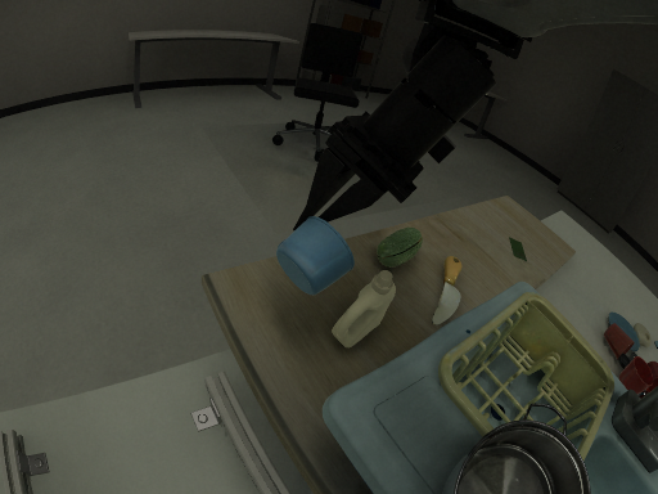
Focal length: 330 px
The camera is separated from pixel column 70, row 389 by 76.5 centimeters.
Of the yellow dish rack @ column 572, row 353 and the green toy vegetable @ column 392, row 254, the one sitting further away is the green toy vegetable.
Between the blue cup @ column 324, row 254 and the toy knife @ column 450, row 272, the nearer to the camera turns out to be the blue cup.
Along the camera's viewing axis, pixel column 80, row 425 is 19.0 centimeters out.
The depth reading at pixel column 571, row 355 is 24.4 centimeters.
